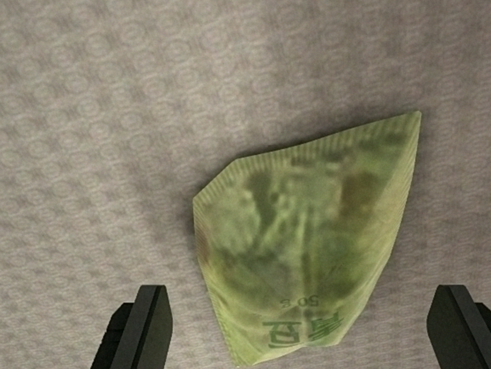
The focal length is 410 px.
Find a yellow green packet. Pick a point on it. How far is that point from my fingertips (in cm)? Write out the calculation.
Where the fingertips would meet: pixel (299, 290), depth ≈ 13.9 cm
Yellow green packet: pixel (302, 224), depth ≈ 13.4 cm
Ahead = object depth − fingertip depth = 13.4 − 13.9 = -0.5 cm
Right of the fingertips ≈ 0.1 cm
Down from the fingertips ≈ -2.2 cm
Total distance = √(ahead² + right² + down²) = √((-0.5)² + 0.1² + (-2.2)²) = 2.3 cm
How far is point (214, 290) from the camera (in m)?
0.17
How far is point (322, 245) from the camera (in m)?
0.14
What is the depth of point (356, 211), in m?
0.13
